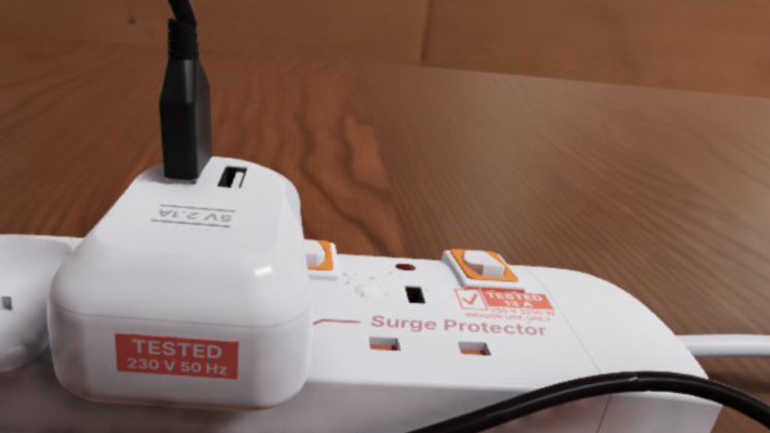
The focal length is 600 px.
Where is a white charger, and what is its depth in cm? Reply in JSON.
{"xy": [195, 289], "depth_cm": 10.8}
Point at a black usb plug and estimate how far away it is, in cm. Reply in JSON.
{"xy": [193, 137], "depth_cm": 13.1}
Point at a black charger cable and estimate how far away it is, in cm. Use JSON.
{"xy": [748, 402], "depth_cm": 12.6}
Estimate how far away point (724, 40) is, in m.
0.568
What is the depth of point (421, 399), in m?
0.136
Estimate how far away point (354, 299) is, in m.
0.161
